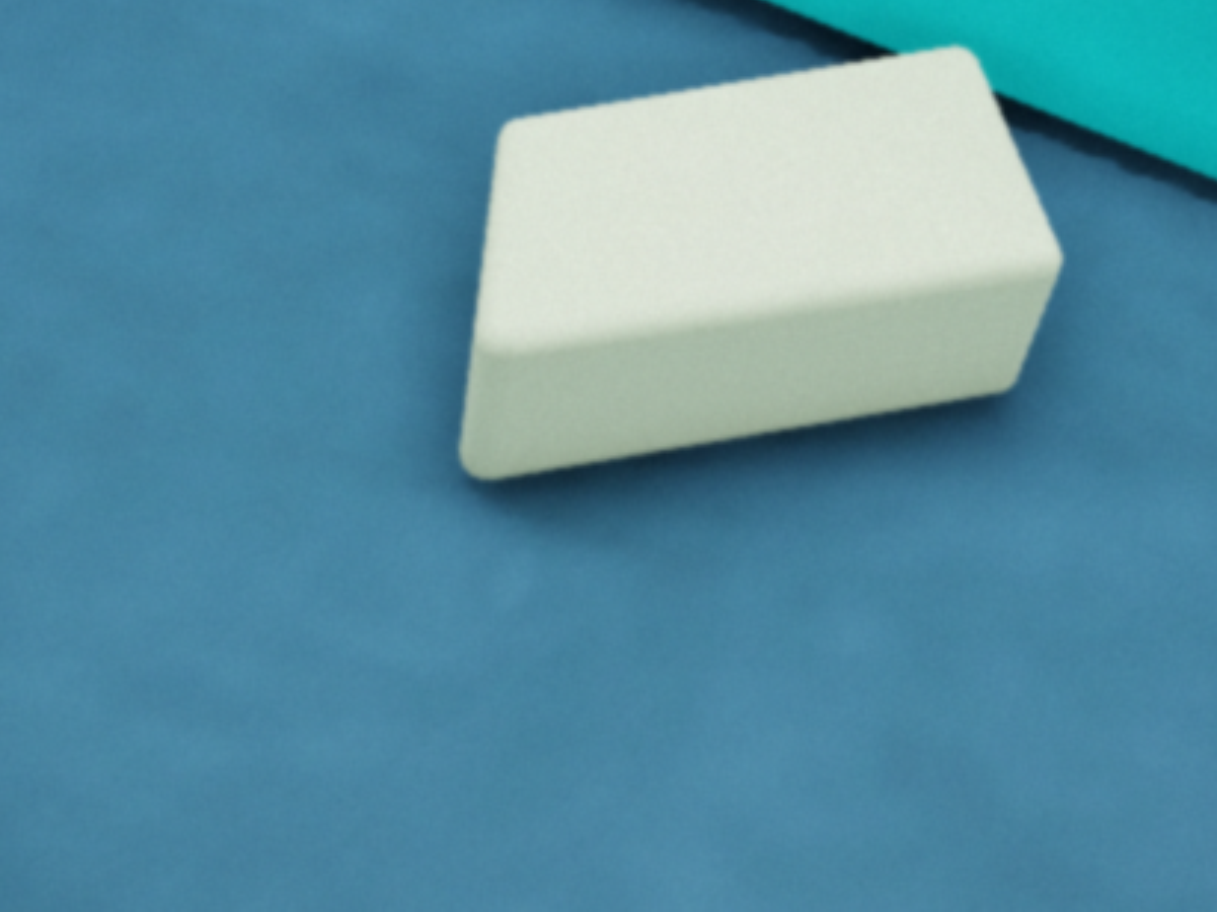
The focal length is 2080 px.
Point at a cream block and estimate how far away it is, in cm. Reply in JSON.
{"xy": [641, 253], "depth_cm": 14.8}
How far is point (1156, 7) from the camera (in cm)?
18.3
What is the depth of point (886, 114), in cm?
16.4
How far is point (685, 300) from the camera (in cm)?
14.6
